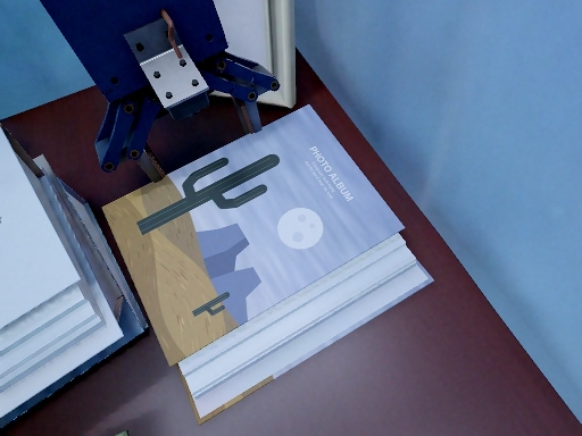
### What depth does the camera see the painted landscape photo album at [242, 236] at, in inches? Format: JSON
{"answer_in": 10}

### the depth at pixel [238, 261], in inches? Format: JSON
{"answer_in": 10}

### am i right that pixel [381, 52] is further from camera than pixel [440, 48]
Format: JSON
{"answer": true}

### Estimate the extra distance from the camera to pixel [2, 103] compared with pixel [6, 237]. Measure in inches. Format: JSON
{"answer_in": 8}

